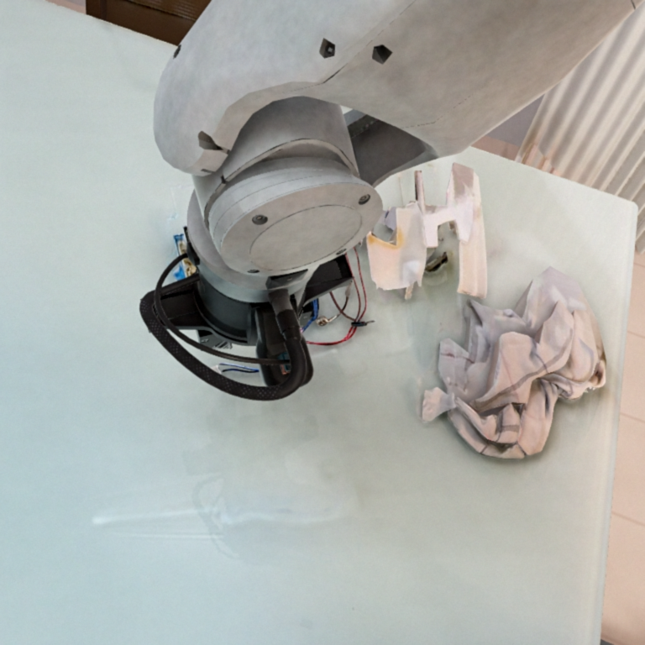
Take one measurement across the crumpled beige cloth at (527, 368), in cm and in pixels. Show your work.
Physical span ≈ 11.6 cm
Opposite edges: (466, 329), (577, 399)
Span in the image = √((577 - 466)² + (399 - 329)²) = 131 px
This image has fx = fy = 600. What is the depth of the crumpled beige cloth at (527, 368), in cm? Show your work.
Depth = focal length × physical span / span in the image = 600 × 11.6 / 131 = 53.1 cm
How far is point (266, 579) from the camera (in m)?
0.45
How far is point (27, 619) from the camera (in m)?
0.42
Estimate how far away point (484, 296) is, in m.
0.57
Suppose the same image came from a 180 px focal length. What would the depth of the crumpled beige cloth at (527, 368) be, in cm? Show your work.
Depth = focal length × physical span / span in the image = 180 × 11.6 / 131 = 15.9 cm
